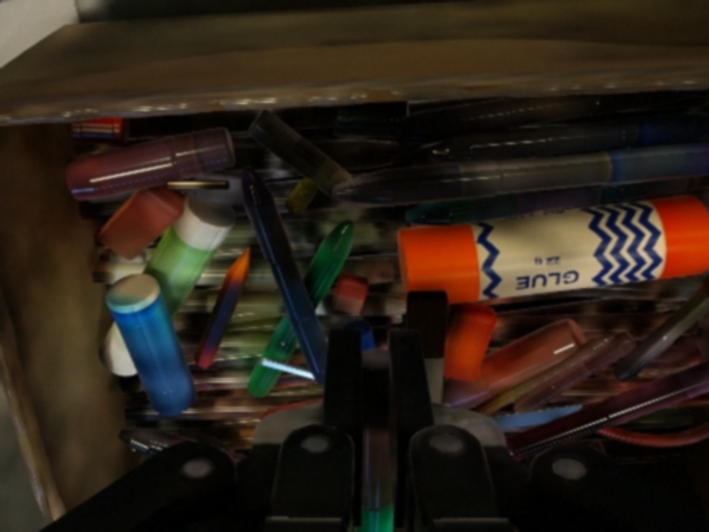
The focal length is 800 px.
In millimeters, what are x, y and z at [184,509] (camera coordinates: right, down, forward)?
(-25, 35, 117)

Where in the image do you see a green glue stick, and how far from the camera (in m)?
(197, 234), 0.238 m

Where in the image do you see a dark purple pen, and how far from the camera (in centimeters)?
[567, 432], 27.1 centimeters

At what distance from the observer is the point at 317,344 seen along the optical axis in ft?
0.82

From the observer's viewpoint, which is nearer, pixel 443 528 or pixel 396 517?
pixel 443 528

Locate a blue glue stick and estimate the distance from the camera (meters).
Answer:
[148,312], 0.240 meters

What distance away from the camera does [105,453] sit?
0.29 metres

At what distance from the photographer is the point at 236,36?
0.24 m

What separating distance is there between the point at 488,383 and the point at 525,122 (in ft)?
0.30

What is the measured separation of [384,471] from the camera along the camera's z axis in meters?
0.18

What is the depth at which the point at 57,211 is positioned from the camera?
0.26 m

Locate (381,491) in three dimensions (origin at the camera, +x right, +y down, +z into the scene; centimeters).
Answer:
(0.6, 5.0, 18.0)

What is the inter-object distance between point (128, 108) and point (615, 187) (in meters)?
0.15

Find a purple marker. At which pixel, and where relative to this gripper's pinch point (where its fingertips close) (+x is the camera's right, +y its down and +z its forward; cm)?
[85, 180], offset (-8.0, -4.7, 5.0)

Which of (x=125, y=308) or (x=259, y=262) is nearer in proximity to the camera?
(x=125, y=308)

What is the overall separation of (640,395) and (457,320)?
65 mm

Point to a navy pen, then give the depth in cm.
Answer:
(285, 279), 23.6 cm

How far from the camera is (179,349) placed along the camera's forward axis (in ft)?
0.85

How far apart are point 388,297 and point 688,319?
99 mm

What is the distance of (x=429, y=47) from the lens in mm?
217

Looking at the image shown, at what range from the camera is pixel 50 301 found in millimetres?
247

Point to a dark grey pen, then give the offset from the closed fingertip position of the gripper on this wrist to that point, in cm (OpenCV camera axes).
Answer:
[399, 193], offset (0.8, -4.2, 4.0)

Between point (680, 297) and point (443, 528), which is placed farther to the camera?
point (680, 297)
